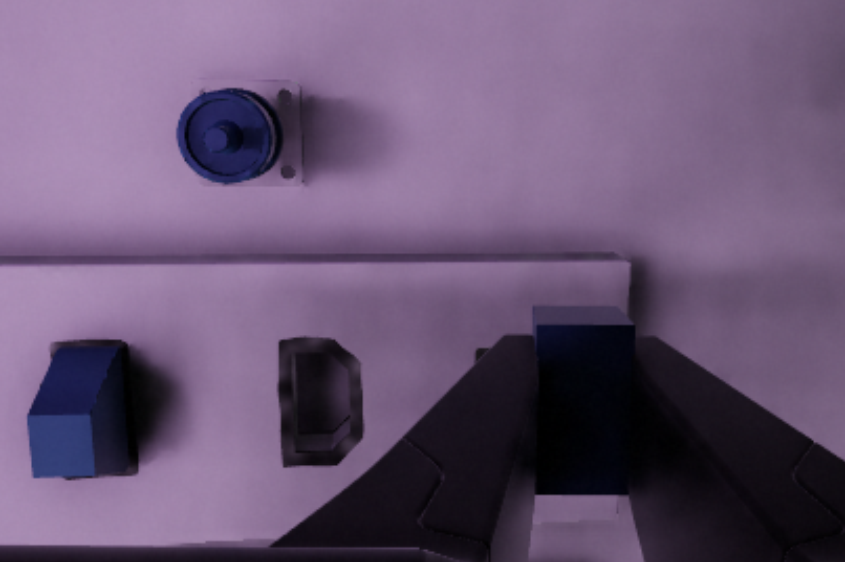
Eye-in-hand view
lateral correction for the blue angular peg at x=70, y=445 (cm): left 7.2
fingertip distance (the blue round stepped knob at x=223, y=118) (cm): 5.9
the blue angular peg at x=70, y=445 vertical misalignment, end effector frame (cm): down 1.6
